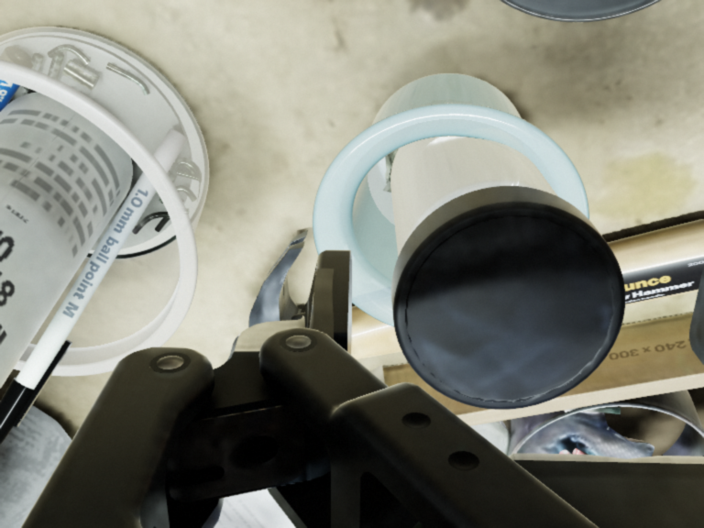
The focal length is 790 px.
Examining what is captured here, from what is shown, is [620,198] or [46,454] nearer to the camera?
[620,198]

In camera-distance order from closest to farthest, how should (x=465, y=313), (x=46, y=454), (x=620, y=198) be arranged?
1. (x=465, y=313)
2. (x=620, y=198)
3. (x=46, y=454)

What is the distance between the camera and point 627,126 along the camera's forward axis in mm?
279

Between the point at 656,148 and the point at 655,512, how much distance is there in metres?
0.22

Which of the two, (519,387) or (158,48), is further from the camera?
(158,48)

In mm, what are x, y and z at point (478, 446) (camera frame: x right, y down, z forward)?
(14, 21, 90)

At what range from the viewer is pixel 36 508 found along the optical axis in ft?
0.28

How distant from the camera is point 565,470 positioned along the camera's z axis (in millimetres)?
97

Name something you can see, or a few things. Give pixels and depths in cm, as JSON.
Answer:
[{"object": "white ballpoint pen", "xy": [132, 213], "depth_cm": 28.1}]

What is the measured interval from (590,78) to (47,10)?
0.619 ft

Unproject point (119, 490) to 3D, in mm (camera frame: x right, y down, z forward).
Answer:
(-26, 26, 89)

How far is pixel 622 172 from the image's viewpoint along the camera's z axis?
29.0cm

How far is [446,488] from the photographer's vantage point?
0.08 metres

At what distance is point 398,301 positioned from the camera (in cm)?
17.1

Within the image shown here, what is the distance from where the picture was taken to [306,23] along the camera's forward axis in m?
0.27

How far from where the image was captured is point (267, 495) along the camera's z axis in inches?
15.06

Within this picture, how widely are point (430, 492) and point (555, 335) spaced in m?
0.10

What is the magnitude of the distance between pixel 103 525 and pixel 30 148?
197 mm
